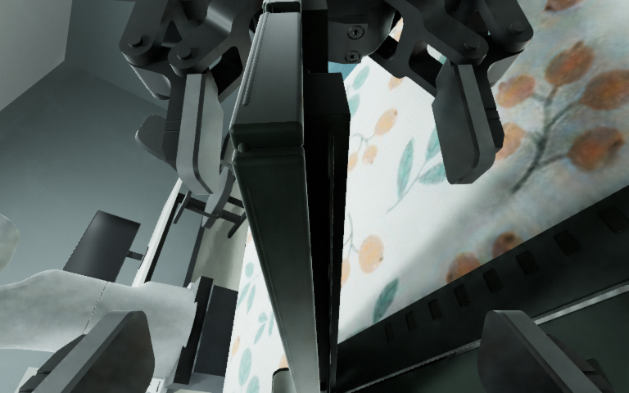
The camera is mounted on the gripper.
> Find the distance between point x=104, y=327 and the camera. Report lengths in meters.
0.070
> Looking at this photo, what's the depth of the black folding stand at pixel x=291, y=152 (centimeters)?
2.4
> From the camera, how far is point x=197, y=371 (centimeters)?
48.1
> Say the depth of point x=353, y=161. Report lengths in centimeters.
30.8
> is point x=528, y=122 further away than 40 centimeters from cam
no
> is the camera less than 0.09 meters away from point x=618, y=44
no
